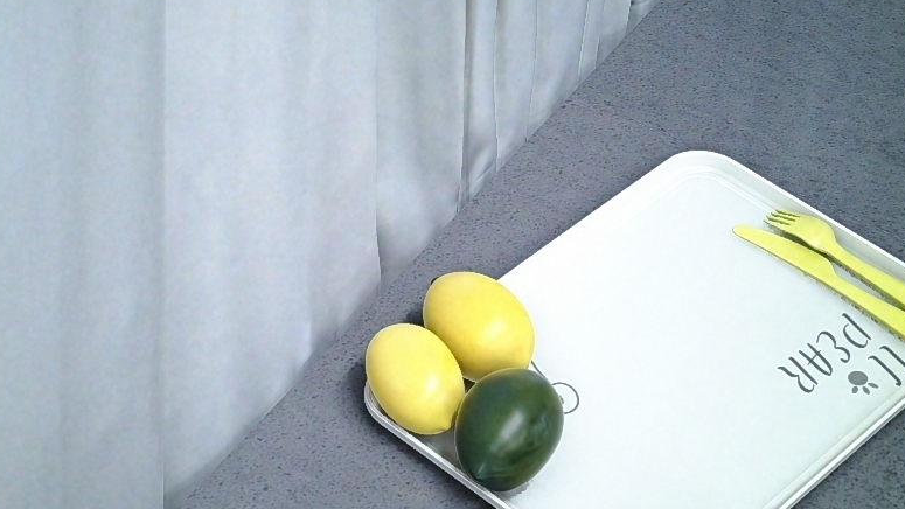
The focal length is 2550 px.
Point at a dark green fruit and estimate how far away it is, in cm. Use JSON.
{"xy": [494, 454], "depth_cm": 154.5}
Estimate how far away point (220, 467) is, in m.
1.588
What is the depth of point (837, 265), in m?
1.763
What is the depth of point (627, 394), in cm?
165.5
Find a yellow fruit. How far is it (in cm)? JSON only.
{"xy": [413, 369], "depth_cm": 158.6}
